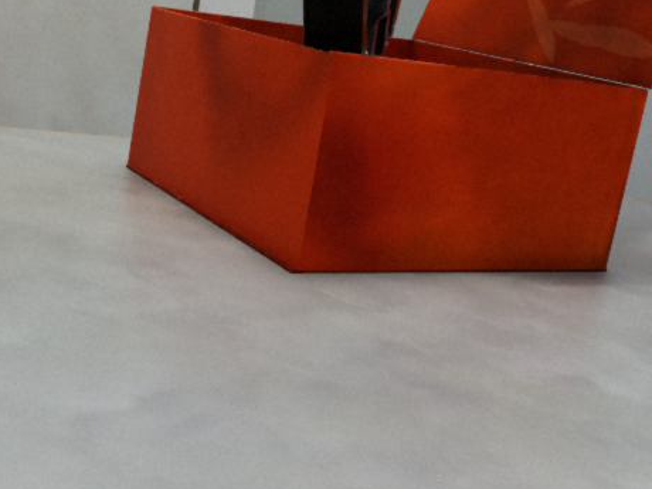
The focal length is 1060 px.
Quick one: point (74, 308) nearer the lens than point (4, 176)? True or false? true
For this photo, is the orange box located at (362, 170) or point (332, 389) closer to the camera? point (332, 389)
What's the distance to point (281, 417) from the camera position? roughly 32.0 centimeters
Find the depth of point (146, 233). roughly 50.4 centimeters
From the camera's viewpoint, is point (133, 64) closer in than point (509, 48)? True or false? false
